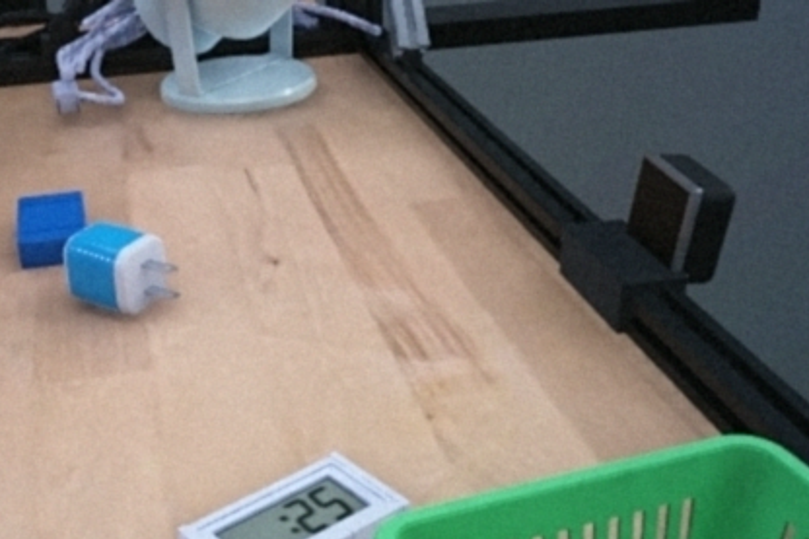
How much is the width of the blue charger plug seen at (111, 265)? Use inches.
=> 1.8 inches
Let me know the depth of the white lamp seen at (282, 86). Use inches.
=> 28.6 inches
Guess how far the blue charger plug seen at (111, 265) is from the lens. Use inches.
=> 18.1 inches
